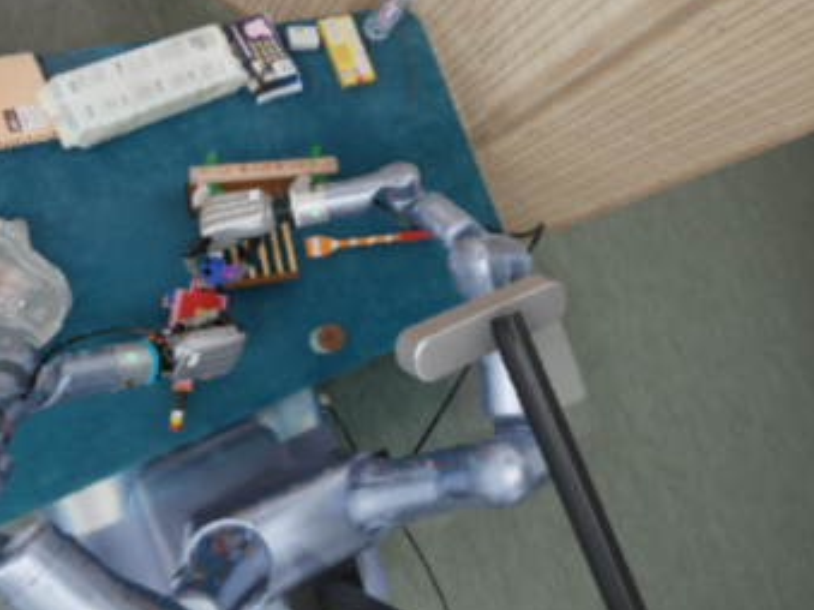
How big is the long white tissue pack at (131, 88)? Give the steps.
Actual size: about 35.0 cm
Opposite edges: (50, 119), (232, 50)
Size in pixels = sqrt((232 - 50)^2 + (119 - 50)^2) = 195 px
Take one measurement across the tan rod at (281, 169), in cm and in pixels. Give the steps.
Actual size: about 24.9 cm
Opposite edges: (189, 176), (338, 165)
Size in pixels = sqrt((338 - 189)^2 + (176 - 165)^2) = 149 px
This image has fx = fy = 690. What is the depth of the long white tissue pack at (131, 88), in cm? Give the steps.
Distance from the camera = focal length * actual size / size in pixels = 690 * 35.0 / 195 = 123.8 cm
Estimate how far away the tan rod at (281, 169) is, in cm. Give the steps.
Distance from the camera = focal length * actual size / size in pixels = 690 * 24.9 / 149 = 115.3 cm
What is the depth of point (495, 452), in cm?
82.0
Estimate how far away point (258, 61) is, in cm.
136.8
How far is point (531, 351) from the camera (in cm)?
41.5
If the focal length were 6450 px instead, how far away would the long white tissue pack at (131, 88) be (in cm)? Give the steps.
Distance from the camera = focal length * actual size / size in pixels = 6450 * 35.0 / 195 = 1157.7 cm
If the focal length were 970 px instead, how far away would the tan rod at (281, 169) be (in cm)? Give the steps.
Distance from the camera = focal length * actual size / size in pixels = 970 * 24.9 / 149 = 162.1 cm
